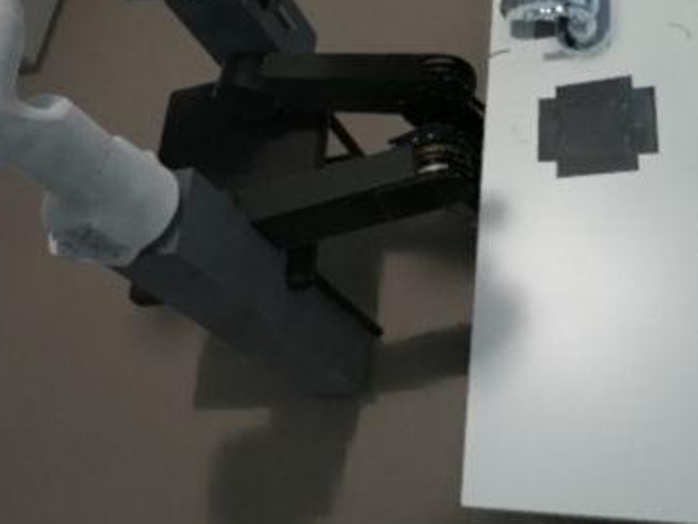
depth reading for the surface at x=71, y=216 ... 1.1 meters
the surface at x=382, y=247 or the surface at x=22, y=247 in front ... the surface at x=382, y=247
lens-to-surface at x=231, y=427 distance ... 1.8 meters
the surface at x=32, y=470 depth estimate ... 2.0 meters
